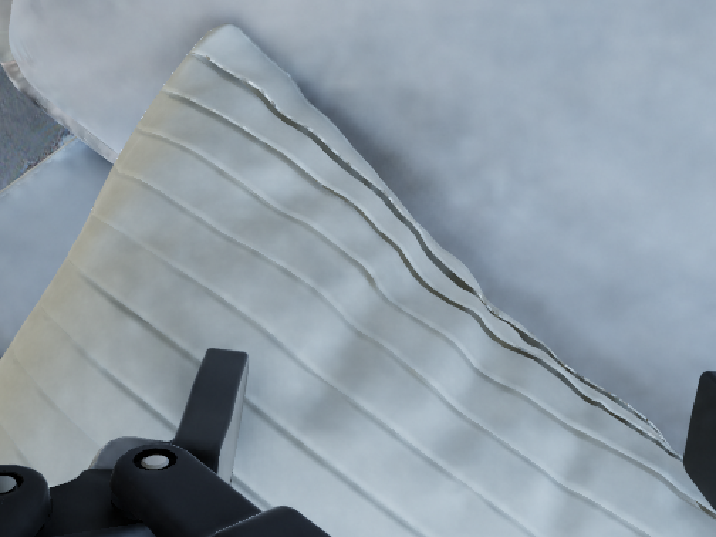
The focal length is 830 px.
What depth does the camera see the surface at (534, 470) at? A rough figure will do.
approx. 17 cm
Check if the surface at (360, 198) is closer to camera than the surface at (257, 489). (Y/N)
N
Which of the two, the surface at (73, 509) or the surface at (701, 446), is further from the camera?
the surface at (701, 446)
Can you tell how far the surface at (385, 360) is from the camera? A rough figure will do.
approx. 17 cm
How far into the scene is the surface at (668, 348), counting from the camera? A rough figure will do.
approx. 24 cm
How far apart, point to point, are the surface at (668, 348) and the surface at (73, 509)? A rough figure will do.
approx. 18 cm
